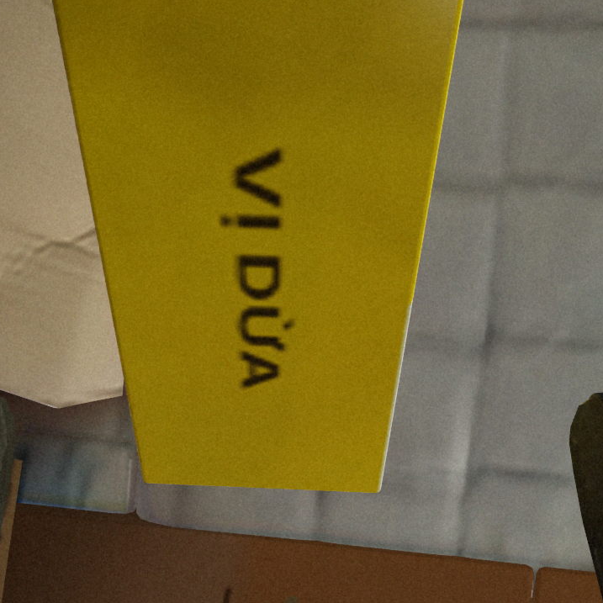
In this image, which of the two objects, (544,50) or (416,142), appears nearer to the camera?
(416,142)

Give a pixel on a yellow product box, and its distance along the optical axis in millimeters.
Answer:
(315,134), 136 millimeters

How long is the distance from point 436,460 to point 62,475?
0.814 ft

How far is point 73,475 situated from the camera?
0.654m

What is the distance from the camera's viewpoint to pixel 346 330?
169mm

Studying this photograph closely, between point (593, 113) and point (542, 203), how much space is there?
6.2 cm

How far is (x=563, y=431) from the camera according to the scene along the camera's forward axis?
24.96 inches

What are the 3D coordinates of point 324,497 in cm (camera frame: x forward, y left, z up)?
(64.0, -1.5, -12.7)

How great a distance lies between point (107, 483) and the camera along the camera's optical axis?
0.654m

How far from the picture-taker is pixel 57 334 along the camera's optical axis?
452 millimetres

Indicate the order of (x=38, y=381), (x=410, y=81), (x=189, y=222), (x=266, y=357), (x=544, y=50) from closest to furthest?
(x=410, y=81)
(x=189, y=222)
(x=266, y=357)
(x=38, y=381)
(x=544, y=50)

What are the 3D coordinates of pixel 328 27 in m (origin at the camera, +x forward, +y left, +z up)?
(0.123, -0.003, 0.035)

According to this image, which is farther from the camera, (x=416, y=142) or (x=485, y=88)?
(x=485, y=88)

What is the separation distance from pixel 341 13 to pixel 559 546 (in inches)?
22.90

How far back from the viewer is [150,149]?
139 millimetres

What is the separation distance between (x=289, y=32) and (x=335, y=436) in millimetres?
94

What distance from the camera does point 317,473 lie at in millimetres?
206

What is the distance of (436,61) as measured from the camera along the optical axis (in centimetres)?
12.6
